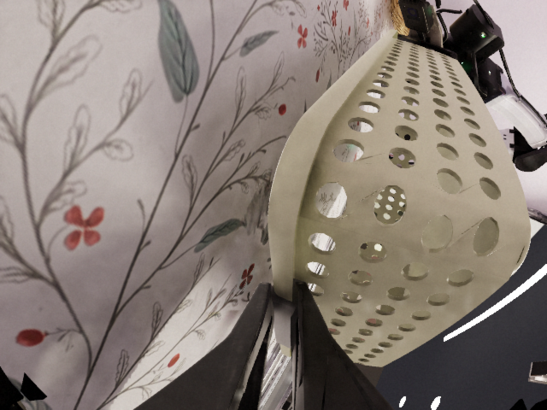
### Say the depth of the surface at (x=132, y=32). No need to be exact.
Roughly 5 cm from the viewpoint.

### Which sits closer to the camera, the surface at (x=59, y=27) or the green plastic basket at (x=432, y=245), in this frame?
Looks like the surface at (x=59, y=27).

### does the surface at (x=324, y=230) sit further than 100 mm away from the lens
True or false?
False

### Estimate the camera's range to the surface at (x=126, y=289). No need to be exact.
Roughly 7 cm.

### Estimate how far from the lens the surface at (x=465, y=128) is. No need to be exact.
8 cm, roughly.

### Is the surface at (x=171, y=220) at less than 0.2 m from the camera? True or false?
True

